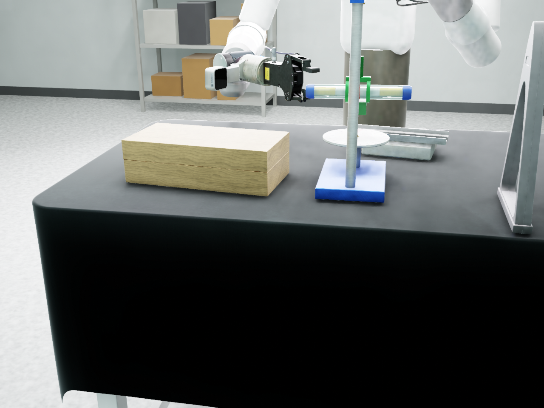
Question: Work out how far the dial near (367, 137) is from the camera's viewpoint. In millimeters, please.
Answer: 1037

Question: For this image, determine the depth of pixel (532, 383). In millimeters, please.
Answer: 901

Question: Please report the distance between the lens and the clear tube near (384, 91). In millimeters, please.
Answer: 1000

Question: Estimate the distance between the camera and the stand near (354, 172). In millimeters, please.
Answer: 953

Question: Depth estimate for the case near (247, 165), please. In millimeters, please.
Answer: 977

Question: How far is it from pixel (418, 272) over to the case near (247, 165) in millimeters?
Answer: 311

